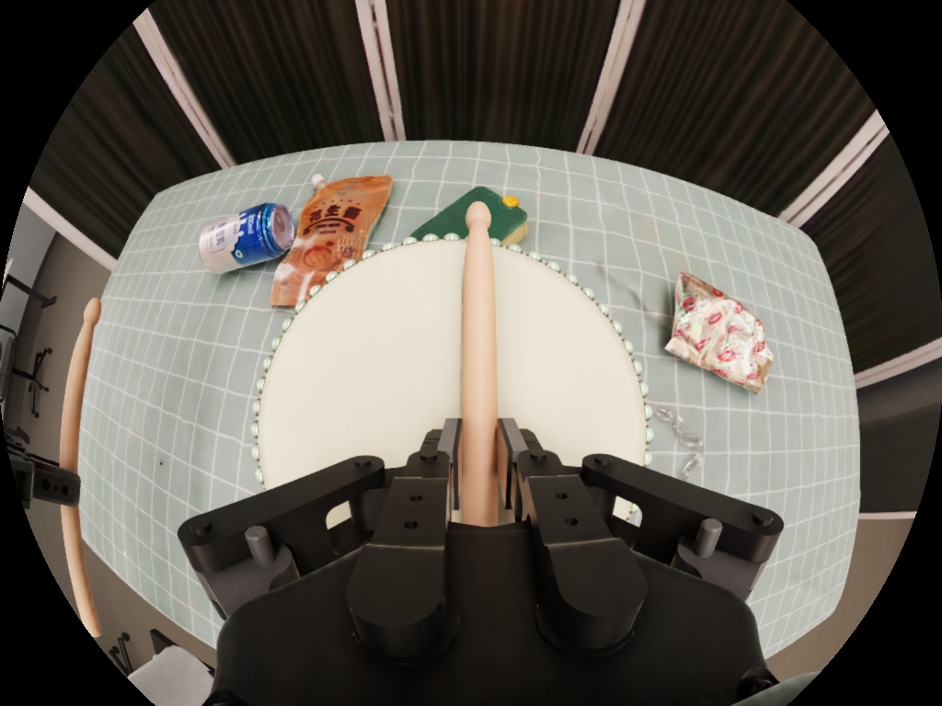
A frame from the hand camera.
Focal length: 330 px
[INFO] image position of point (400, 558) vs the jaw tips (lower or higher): lower
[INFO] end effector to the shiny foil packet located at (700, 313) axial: 142 mm
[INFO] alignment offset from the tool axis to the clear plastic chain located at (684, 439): 199 mm to the right, 59 mm down
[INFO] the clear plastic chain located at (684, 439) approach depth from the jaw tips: 123 mm
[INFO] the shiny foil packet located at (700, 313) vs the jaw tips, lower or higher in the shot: higher
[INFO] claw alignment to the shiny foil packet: 220 mm to the right, 61 mm up
